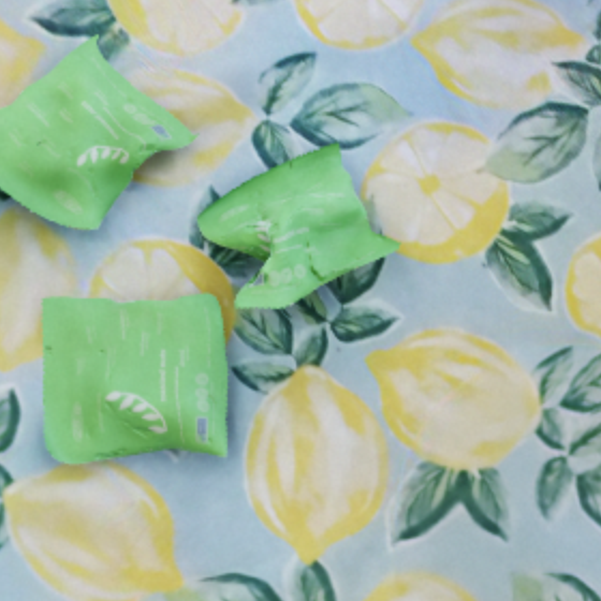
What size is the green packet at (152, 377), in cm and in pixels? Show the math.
Actual size: about 9.2 cm
Endpoints: (43, 380), (227, 376)
Apparent size = sqrt((227 - 43)^2 + (380 - 376)^2) = 184 px
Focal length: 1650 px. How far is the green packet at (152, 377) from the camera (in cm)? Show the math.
Depth = focal length * actual size / apparent size = 1650 * 9.2 / 184 = 82.5 cm
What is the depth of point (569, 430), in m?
0.799
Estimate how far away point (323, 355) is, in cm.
82.0
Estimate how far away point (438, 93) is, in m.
0.863
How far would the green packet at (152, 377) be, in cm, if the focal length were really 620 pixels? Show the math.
Depth = focal length * actual size / apparent size = 620 * 9.2 / 184 = 31.0 cm
